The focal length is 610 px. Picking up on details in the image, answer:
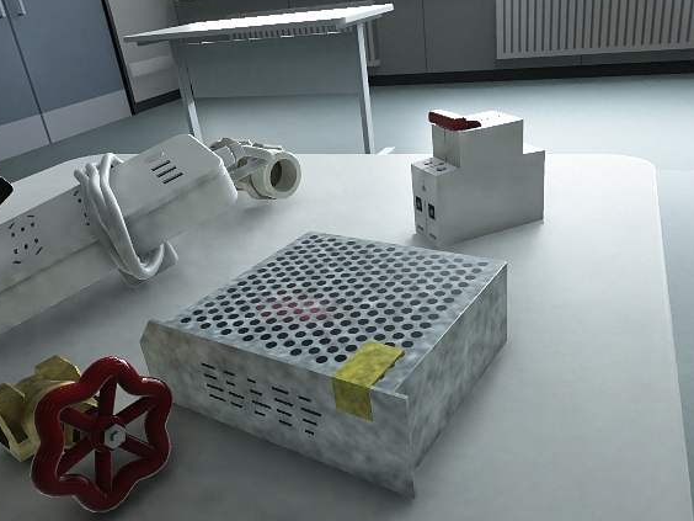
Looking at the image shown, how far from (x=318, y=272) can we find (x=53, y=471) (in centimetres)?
12.6

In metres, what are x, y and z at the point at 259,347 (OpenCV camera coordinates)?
(-0.031, 0.031, 0.217)

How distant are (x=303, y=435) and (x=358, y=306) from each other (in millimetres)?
53

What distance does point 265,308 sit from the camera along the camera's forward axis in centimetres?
24.3

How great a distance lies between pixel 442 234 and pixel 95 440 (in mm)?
229

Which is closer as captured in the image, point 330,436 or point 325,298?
point 330,436

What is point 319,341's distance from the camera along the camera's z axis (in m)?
0.216

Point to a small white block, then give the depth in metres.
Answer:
[487, 185], 0.365 metres

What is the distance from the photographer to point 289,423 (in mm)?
219

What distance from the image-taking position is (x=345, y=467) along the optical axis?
0.212 m

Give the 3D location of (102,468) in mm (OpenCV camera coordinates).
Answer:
(-83, 71, 206)

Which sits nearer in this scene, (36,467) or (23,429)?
(36,467)

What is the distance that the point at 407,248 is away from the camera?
27.9 cm

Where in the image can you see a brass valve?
(22, 409)

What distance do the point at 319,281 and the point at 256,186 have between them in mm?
220

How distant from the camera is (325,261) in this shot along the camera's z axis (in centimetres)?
27.7

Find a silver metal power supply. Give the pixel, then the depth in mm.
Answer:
(313, 320), 230 mm

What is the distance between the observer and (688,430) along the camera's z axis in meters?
1.208

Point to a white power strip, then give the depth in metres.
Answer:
(85, 218), 0.337 metres

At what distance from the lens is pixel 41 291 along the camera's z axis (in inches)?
12.45
